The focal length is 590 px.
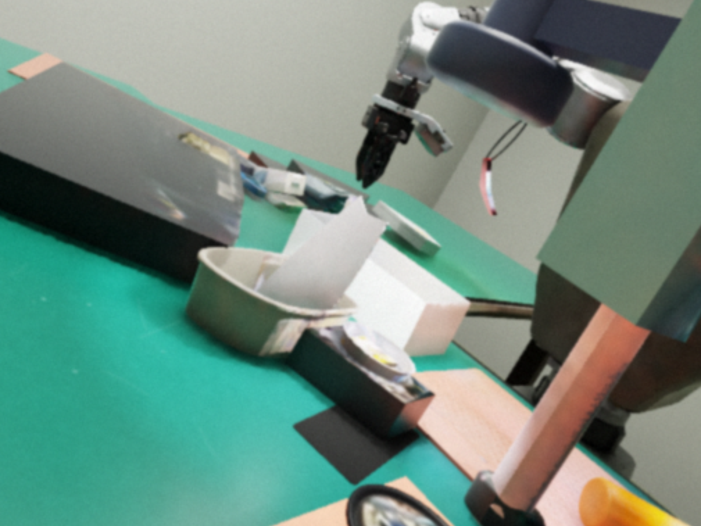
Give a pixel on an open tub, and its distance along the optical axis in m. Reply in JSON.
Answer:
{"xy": [243, 321], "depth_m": 0.383}

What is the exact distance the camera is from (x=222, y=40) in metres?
1.94

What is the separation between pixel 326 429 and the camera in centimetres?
36.7

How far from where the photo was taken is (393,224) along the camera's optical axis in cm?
98.2

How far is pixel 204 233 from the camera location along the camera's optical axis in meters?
0.42

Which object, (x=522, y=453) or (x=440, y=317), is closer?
(x=522, y=453)

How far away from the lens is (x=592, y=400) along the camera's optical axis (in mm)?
337

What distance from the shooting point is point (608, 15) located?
335 millimetres

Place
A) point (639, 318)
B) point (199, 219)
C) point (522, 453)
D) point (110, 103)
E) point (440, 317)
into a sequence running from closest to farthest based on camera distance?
point (639, 318) < point (522, 453) < point (199, 219) < point (440, 317) < point (110, 103)

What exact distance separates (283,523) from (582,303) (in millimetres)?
462

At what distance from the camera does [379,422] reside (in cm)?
38.9

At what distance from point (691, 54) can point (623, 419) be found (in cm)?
48.6

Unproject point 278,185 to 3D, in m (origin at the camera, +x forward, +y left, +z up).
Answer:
(0.787, 0.102, 0.110)

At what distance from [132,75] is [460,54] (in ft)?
5.56

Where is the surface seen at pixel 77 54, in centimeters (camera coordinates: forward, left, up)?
(162.1, 82.9, 62.9)

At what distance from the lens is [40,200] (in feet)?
1.24

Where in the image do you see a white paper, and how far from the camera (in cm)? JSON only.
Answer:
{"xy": [315, 282], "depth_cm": 43.7}

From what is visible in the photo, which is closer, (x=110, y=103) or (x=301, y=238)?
(x=301, y=238)

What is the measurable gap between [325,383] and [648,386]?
1.203ft
